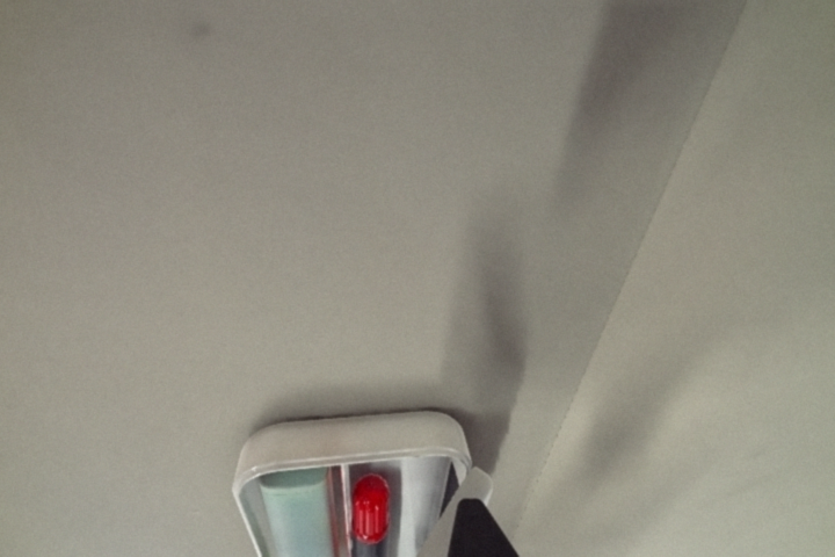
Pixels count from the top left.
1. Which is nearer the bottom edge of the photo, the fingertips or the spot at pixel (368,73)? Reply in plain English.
The fingertips are closer to the bottom edge than the spot at pixel (368,73).
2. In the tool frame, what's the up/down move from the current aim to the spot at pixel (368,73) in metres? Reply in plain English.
In the end effector frame, the vertical misalignment between the approach axis and the spot at pixel (368,73) is 0.091 m up.
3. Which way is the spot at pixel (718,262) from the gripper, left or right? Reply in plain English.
Measured against the claw, the spot at pixel (718,262) lies right.
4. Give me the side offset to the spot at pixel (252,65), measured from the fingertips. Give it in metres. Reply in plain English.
The sideways correction needed to align the end effector with the spot at pixel (252,65) is 0.044 m left.
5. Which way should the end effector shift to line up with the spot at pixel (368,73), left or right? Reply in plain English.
The spot at pixel (368,73) is positioned to the gripper's left.
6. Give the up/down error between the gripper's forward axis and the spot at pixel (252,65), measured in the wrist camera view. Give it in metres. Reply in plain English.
Relative to where the jaws point in the wrist view, the spot at pixel (252,65) is 0.092 m up.
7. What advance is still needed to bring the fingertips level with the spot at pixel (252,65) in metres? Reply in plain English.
Along where the gripper points, the separation between its tips and the spot at pixel (252,65) is 0.023 m.
